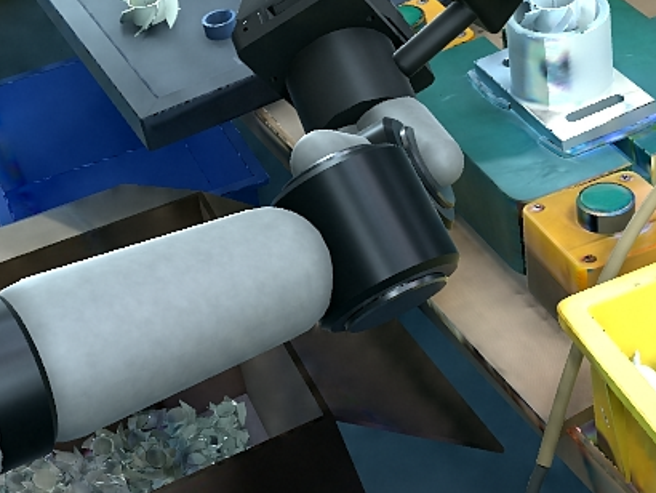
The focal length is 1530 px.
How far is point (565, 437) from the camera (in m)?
0.73
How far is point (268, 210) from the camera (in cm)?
59.9
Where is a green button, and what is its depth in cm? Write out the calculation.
Pixel: (600, 199)
Opposite edges: (580, 198), (630, 198)
Size in the image = 630 - 580 = 50 px
Actual size: about 2.4 cm
Distance from the camera = focal length * actual size / size in the image = 1530 * 2.4 / 50 = 73.4 cm
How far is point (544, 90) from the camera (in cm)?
82.8
